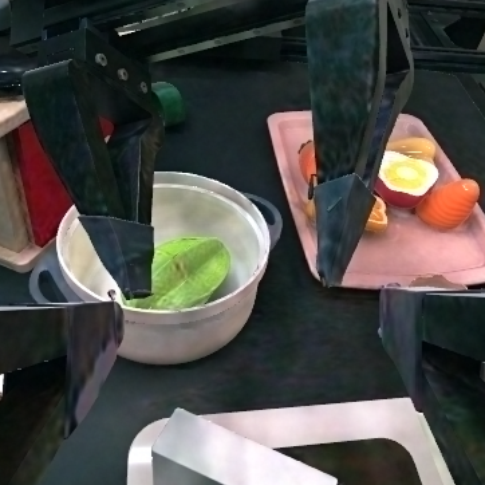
If I want the jaws centered on the spot at (73, 117) vertically in the wrist view, how far up or down do I go? No need to be exact. -> Shift 4 centimeters up to line up.
Which direction and how far sideways to align the fingertips with the toy food at (409, 181)? No need to be exact. -> About 11 centimeters right.
What forward distance along the tool axis separates the fingertips from the toy food at (409, 181)? No need to be exact. -> 31 centimeters in the pointing direction.
Can you tell how far the spot at (60, 273) is from the camera? No need to be exact. -> Close to 31 centimeters.
What's the along-axis gap between the gripper tips and the spot at (73, 117)? No need to be exact. -> Roughly 6 centimeters ahead of the tips.
Side offset from my fingertips to the spot at (73, 117)? No need to be exact. -> Best guess: 6 centimeters left.
How far must I translate sideways so my jaws align with the spot at (60, 273)? No need to be exact. -> About 11 centimeters left, I think.
